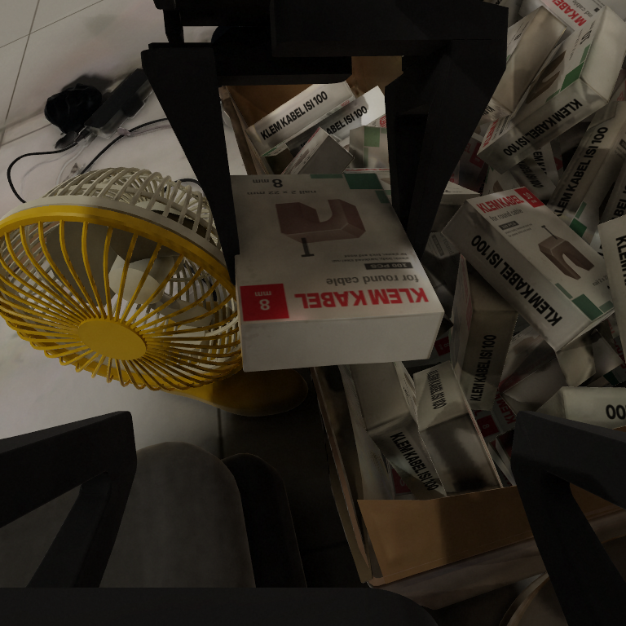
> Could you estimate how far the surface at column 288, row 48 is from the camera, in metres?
About 0.16 m.
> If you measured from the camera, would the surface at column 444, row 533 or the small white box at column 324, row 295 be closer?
Closer: the small white box at column 324, row 295
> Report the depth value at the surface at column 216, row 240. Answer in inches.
That's 20 in.
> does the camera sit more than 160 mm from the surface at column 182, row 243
yes
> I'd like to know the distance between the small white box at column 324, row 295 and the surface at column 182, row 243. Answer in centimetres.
I get 22 cm.
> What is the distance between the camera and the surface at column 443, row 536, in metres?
Close to 0.22 m.
